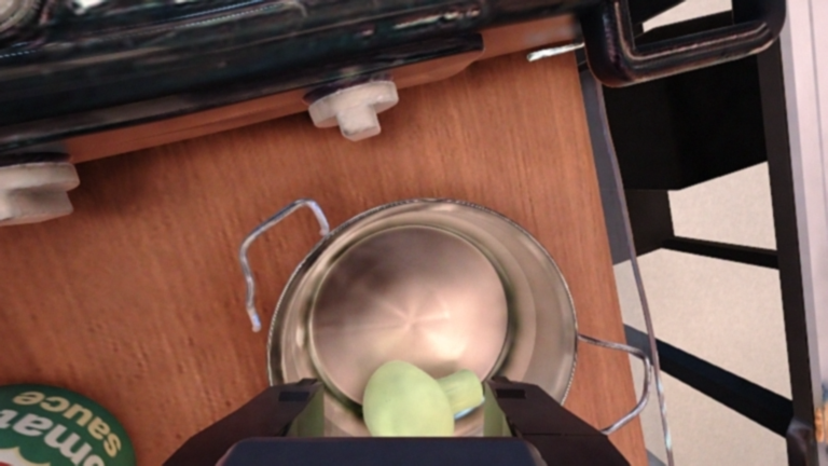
Question: how far till the fingertips are even with the green toy vegetable at (405,402)
Answer: 1.9 centimetres

Question: Looking at the image, is the point at (43,248) situated on the gripper's left or right?
1: left 2: right
Answer: 1

Question: What is the two-direction offset between the gripper axis and the point at (358,200)?
1: left: 1.8 centimetres, then up: 5.3 centimetres 2: left: 1.8 centimetres, then down: 5.3 centimetres
Answer: 1

Question: Is the point at (409,330) less than 11 centimetres from where the fingers end?
1: No 2: Yes
Answer: 2

Question: What's the range from the camera to the point at (358,200)?
1: 6.7 centimetres 2: 3.1 centimetres 3: 14.1 centimetres
Answer: 3

